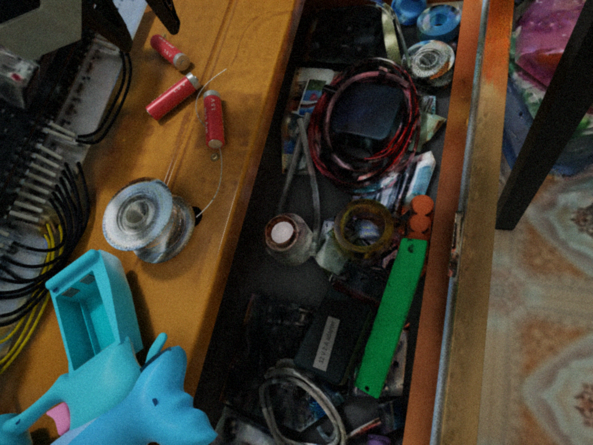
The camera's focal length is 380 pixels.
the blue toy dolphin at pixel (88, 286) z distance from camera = 265 mm
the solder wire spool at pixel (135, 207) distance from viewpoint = 272 mm
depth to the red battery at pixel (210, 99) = 309 mm
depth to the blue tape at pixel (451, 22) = 417 mm
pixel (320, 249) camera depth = 378 mm
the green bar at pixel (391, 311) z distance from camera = 318 mm
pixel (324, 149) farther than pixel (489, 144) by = 141 mm
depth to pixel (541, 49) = 685 mm
